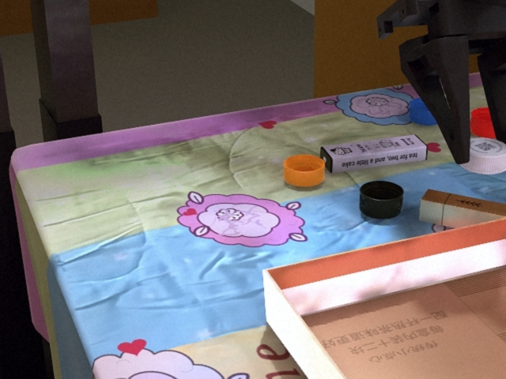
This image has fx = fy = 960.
Q: depth from camera for the black bottle cap at x=380, y=200
A: 0.657 m
Q: Would the yellow-orange bottle cap at x=307, y=166 go between two walls 0.05 m apart? Answer yes or no.
A: yes
Q: How far should the jaws open to grab the black bottle cap at x=380, y=200?
A: 0.030 m
